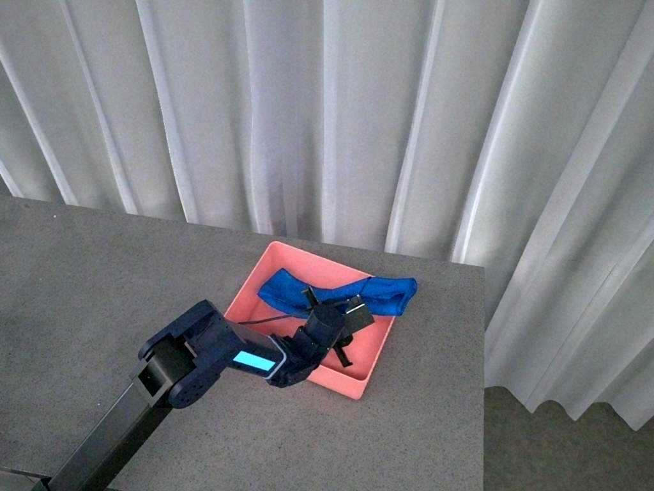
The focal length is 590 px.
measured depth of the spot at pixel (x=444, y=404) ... 117 cm
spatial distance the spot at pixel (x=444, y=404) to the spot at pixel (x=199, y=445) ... 48 cm
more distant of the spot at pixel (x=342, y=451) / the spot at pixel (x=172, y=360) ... the spot at pixel (x=342, y=451)
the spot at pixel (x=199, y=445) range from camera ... 111 cm
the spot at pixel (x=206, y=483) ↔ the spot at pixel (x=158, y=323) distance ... 36 cm
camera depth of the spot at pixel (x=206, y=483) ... 107 cm
